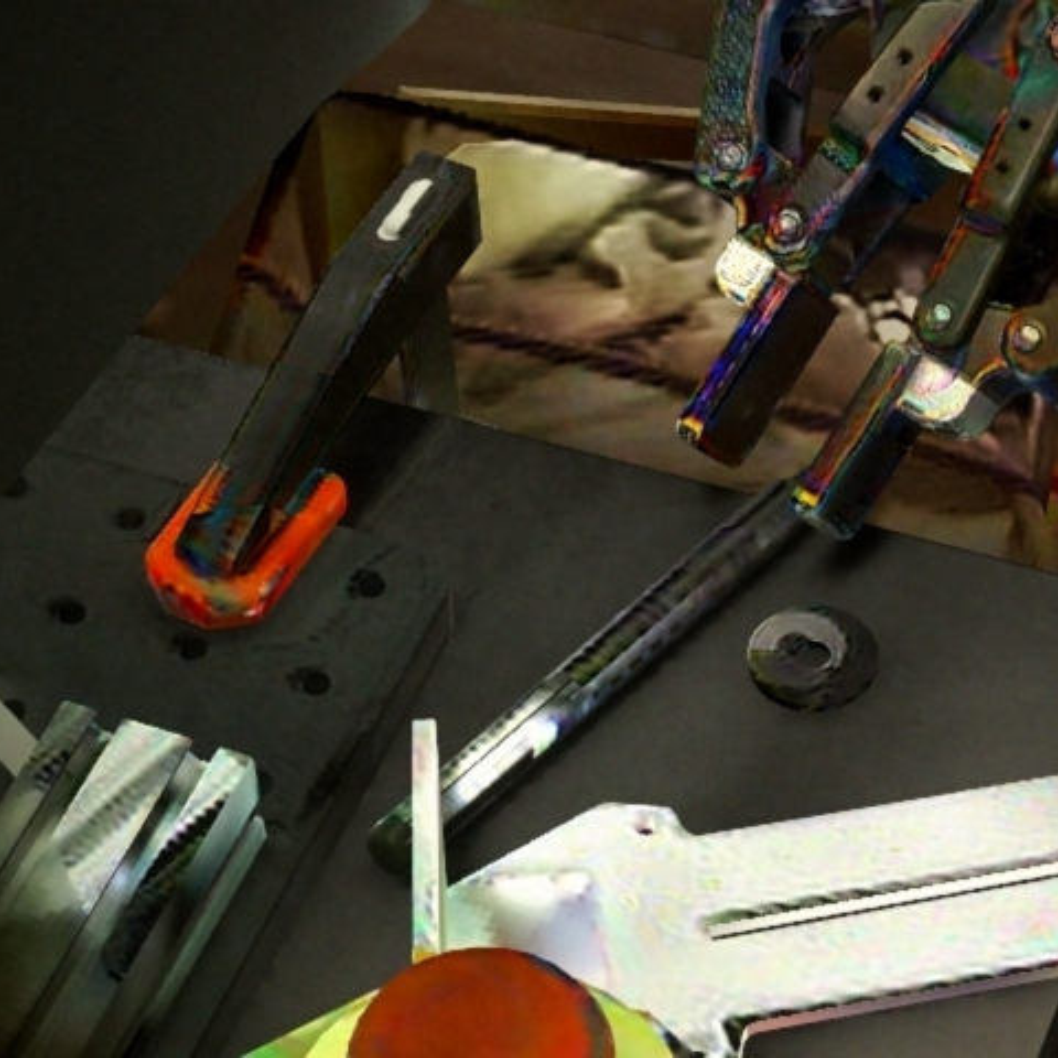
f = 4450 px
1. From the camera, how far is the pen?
roughly 827 millimeters
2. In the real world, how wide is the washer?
roughly 25 millimeters
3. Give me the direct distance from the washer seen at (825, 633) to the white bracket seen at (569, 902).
roughly 80 millimeters
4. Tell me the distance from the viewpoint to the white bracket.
roughly 803 millimeters
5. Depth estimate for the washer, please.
roughly 847 millimeters
